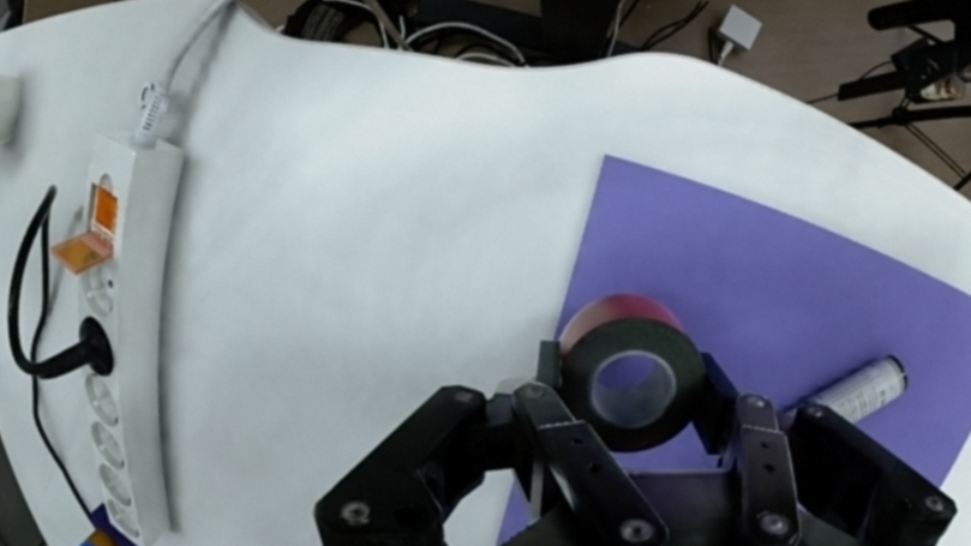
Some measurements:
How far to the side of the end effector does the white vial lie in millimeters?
The side-to-side move that centers the gripper on the white vial is 146 millimetres to the right.

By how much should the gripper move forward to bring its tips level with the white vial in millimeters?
The along-axis distance from the fingertips to the white vial works out to 18 millimetres.

